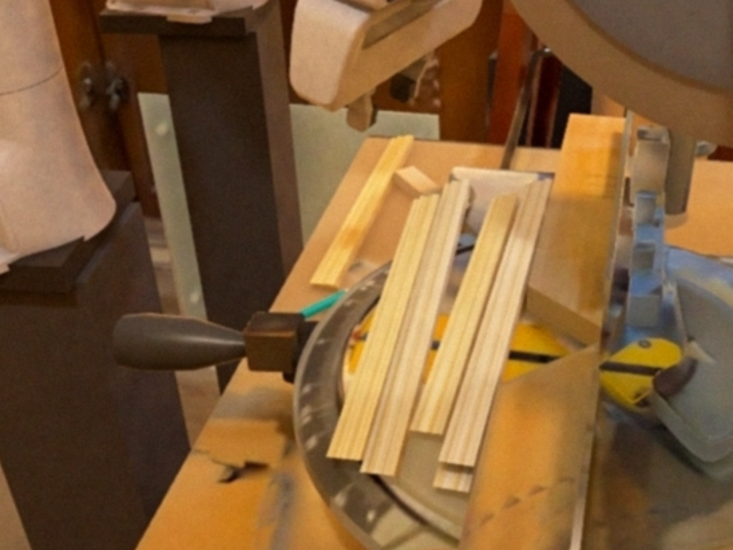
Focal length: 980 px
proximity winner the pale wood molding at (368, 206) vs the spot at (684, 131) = The spot at (684, 131)
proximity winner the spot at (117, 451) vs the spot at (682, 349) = The spot at (682, 349)
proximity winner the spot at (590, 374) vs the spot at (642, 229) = The spot at (590, 374)
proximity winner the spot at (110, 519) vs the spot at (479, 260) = The spot at (479, 260)
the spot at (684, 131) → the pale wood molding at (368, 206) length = 45.7 cm
